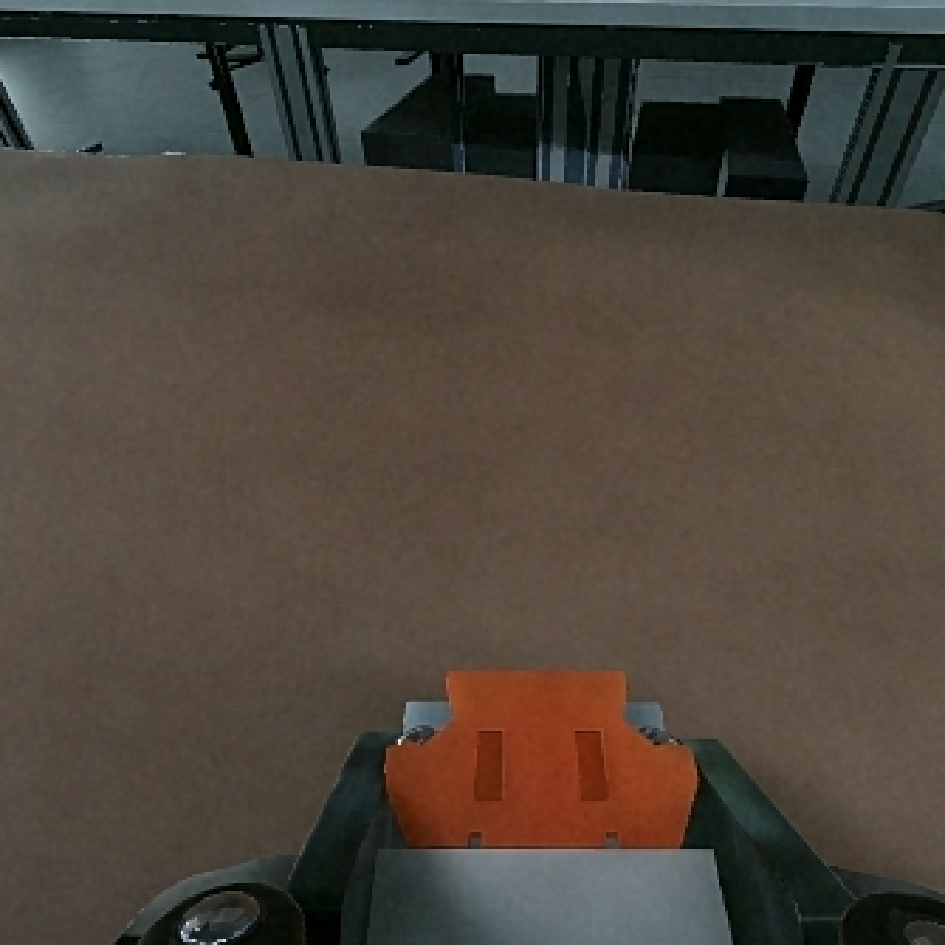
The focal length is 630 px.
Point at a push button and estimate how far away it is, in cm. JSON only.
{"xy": [511, 819], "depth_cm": 7.1}
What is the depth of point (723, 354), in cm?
23.5
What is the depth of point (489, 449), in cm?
19.9
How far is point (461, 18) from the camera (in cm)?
88.2
